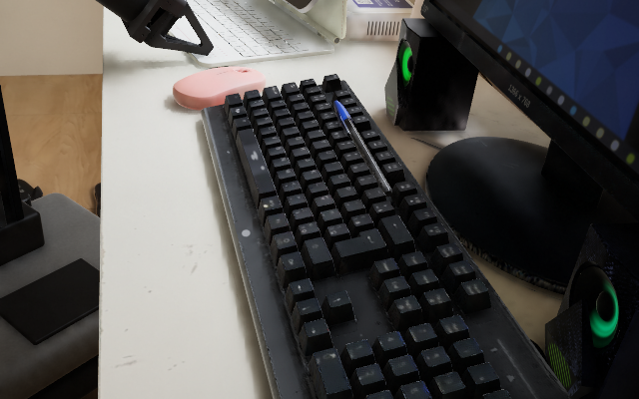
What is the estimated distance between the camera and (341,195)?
1.686 ft

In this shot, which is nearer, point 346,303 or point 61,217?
point 346,303

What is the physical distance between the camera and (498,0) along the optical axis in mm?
583

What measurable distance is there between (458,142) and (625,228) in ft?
0.964

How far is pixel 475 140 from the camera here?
0.676 meters

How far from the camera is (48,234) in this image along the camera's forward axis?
1.464 metres

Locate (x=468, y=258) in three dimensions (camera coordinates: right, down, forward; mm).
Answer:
(100, 40, 458)

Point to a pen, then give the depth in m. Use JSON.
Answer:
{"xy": [343, 114], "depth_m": 0.605}

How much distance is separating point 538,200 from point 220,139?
28.6cm

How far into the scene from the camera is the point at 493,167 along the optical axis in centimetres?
61.7

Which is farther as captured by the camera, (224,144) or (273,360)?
(224,144)

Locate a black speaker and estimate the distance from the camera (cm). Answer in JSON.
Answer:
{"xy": [428, 69], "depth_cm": 67.0}

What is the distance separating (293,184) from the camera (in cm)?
53.2

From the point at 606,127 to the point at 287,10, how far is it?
2.093 ft

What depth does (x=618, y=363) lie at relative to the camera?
37.4cm

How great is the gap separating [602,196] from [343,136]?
23.0cm

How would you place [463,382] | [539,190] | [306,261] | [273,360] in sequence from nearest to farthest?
[463,382]
[273,360]
[306,261]
[539,190]

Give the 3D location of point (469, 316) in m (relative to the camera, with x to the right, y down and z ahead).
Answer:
(0.091, 0.071, 0.415)

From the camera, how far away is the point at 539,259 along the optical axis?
1.677ft
